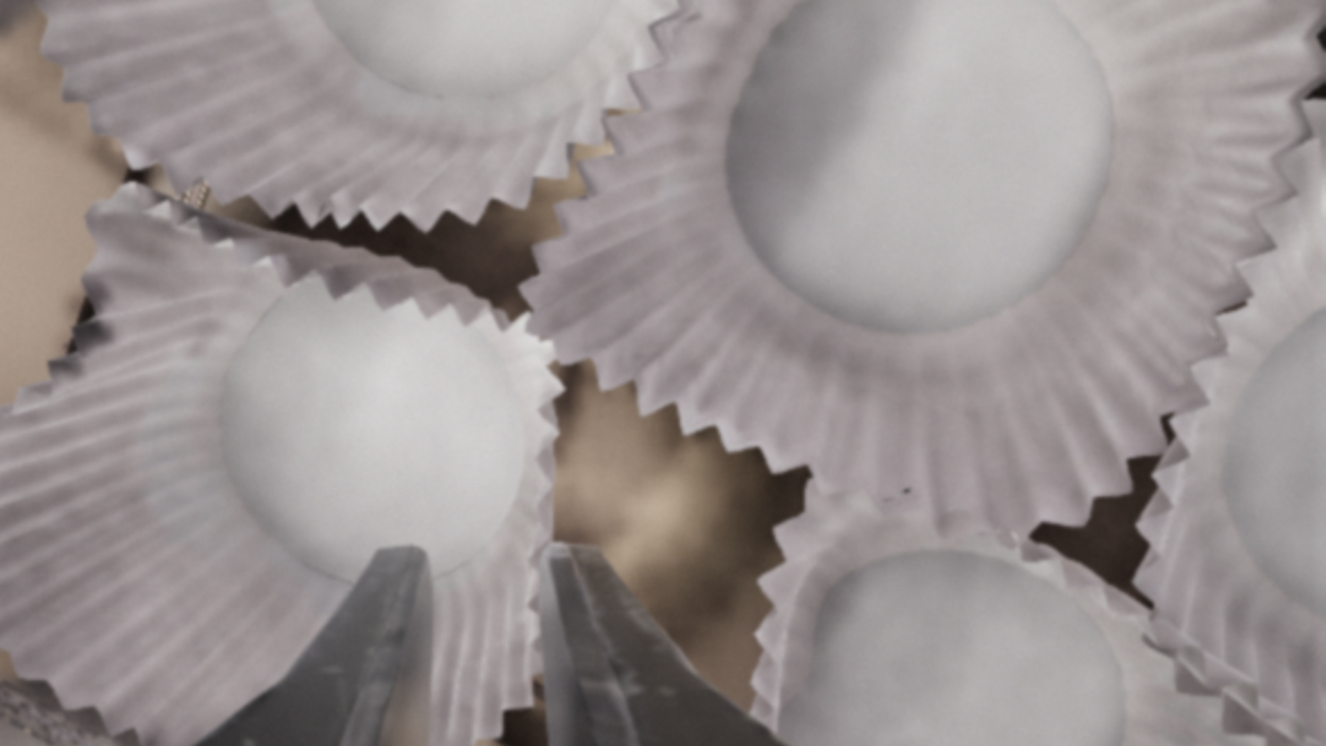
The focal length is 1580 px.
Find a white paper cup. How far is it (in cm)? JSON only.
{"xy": [1093, 46], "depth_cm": 16.3}
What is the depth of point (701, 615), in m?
0.192
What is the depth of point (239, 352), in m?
0.199
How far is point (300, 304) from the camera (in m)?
0.195
